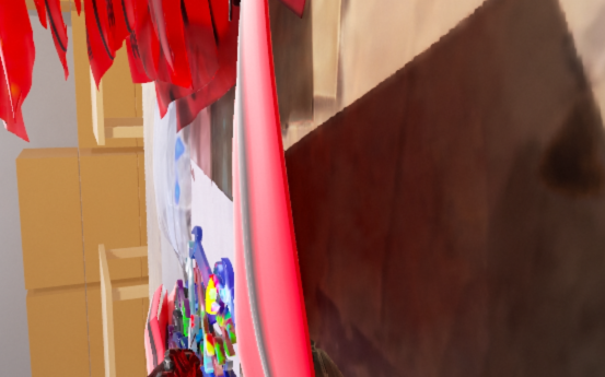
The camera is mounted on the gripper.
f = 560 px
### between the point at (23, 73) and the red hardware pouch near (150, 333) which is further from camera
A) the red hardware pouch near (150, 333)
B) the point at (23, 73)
A

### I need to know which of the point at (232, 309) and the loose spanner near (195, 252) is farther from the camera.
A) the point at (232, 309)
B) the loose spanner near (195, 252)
B

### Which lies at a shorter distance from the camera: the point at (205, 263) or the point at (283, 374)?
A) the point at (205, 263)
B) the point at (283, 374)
B

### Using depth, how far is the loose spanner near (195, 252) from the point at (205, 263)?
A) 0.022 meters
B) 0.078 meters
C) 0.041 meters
C

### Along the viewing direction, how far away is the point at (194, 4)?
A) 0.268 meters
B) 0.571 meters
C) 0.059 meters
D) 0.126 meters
A

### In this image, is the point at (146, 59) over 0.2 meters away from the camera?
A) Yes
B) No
A

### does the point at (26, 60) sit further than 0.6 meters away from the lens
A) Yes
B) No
B

